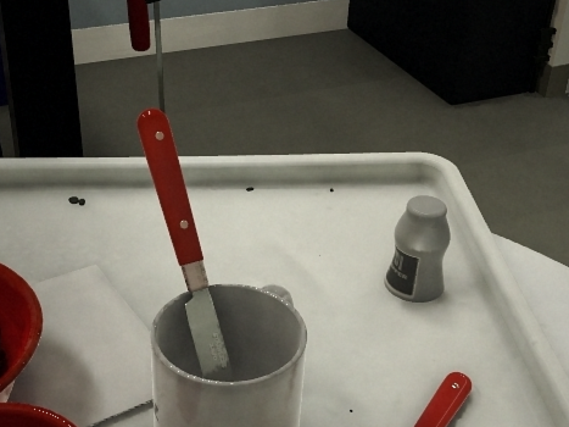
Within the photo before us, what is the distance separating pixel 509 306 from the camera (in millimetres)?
626

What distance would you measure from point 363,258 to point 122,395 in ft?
0.744

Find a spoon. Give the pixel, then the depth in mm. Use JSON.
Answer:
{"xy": [453, 400], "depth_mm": 557}

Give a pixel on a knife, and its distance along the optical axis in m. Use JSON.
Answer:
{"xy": [179, 231], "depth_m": 0.491}

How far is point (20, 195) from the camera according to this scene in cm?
74.4

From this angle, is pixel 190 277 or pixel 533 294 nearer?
pixel 190 277

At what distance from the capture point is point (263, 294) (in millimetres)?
500

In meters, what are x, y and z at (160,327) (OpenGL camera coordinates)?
(-0.065, -0.060, -0.480)

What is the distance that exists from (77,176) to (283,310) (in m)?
0.318

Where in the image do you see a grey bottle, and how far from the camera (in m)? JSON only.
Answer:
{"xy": [403, 275], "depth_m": 0.650}

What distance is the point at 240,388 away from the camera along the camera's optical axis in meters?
0.440

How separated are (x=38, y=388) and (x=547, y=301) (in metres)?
0.365

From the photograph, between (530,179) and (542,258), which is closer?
(542,258)

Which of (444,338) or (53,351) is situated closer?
(53,351)

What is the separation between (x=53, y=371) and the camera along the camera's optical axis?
56.9 cm

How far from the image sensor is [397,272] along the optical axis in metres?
0.654

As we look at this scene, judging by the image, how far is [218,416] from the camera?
1.473 ft

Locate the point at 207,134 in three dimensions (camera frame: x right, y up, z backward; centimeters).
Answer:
(-19.9, 20.3, -238.6)

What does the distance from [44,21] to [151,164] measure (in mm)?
545

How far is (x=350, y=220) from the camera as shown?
0.740m
